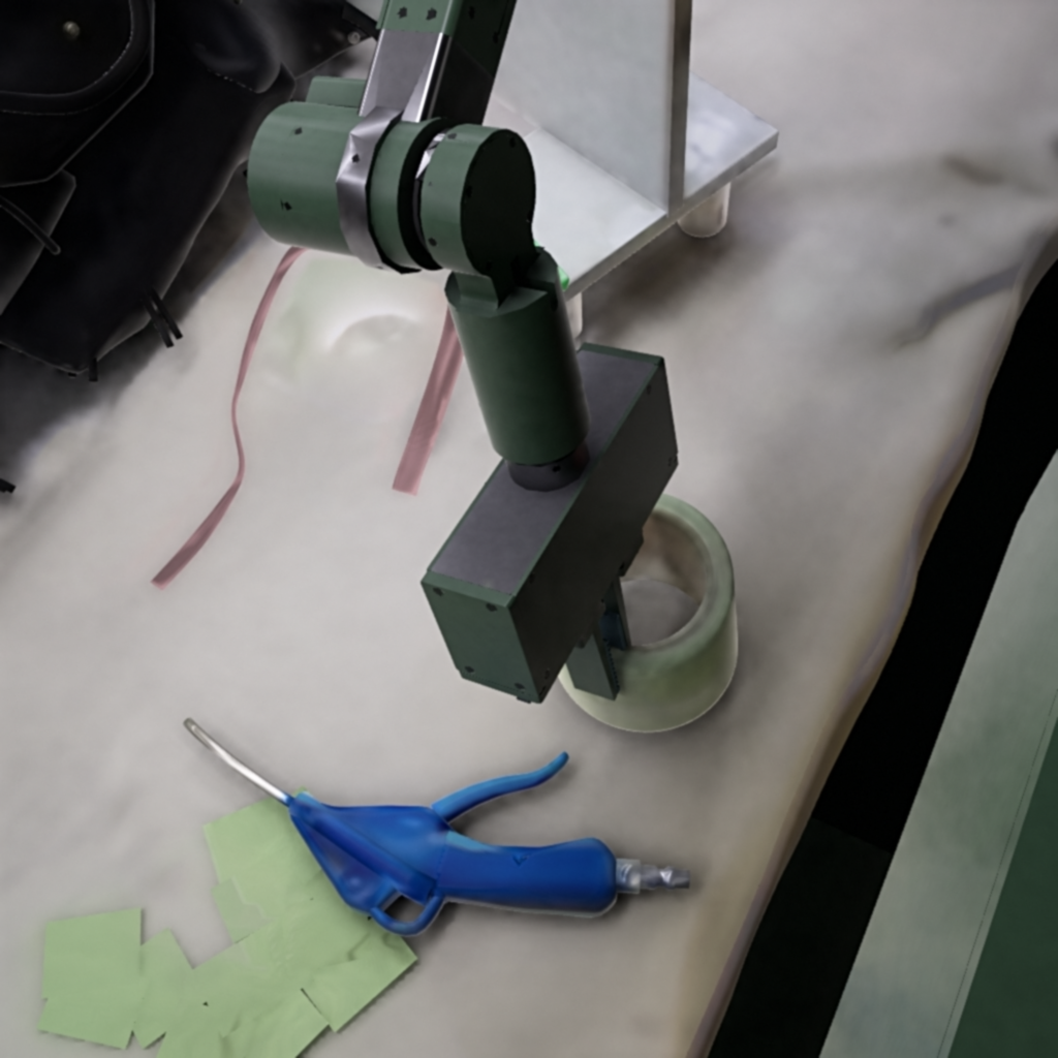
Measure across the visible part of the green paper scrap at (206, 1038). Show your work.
Physical span: about 4.3 cm
Edges: (168, 1027), (246, 1051)
Span in pixels = sqrt((246 - 168)^2 + (1051 - 1027)^2) = 82 px
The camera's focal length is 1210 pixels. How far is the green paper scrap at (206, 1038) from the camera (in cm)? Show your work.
Depth = focal length * physical span / span in pixels = 1210 * 4.3 / 82 = 63.5 cm
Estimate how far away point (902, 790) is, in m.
1.412
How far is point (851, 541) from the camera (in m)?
0.741
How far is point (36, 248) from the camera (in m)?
0.758
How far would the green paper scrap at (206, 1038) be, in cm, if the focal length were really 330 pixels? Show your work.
Depth = focal length * physical span / span in pixels = 330 * 4.3 / 82 = 17.3 cm
